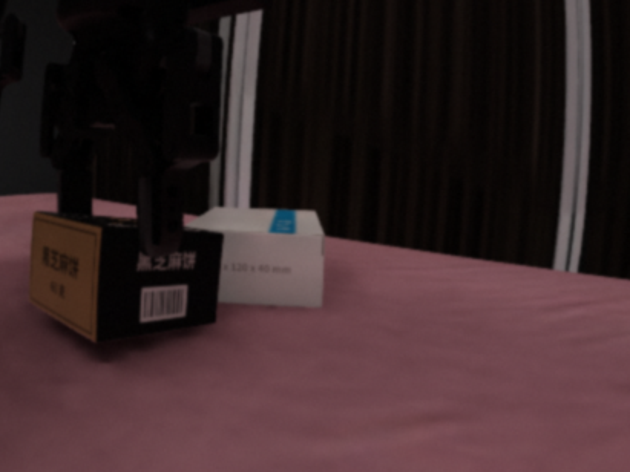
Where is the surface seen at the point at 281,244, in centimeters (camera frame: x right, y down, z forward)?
(-2.1, 0.5, 28.7)

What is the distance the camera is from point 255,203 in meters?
0.90

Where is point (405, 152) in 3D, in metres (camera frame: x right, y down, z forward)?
(0.170, -0.158, 0.841)

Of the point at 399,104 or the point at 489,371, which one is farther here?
the point at 399,104

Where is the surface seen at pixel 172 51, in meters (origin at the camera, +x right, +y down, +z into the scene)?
(-0.062, -0.078, 0.178)

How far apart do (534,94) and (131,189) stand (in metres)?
1.23

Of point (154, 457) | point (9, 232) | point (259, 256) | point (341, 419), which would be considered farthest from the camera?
point (9, 232)

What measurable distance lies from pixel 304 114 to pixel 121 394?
748 millimetres

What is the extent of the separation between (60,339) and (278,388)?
4.80 inches

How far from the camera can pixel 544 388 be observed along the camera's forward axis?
18.3 centimetres

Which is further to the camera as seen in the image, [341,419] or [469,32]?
[469,32]

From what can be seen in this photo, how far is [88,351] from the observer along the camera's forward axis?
20.4 centimetres

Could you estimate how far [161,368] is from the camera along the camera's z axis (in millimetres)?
197

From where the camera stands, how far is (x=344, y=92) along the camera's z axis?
837 mm

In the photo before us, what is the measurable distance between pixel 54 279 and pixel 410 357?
0.610ft

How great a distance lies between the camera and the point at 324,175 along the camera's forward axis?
868 millimetres

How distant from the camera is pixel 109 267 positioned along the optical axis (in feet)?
0.62

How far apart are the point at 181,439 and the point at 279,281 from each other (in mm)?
154

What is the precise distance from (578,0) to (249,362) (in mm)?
920

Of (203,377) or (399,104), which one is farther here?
(399,104)

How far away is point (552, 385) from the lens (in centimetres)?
18.5

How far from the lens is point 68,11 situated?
18.3 centimetres

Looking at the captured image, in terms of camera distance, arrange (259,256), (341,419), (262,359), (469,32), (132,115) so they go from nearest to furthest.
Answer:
(341,419) < (132,115) < (262,359) < (259,256) < (469,32)
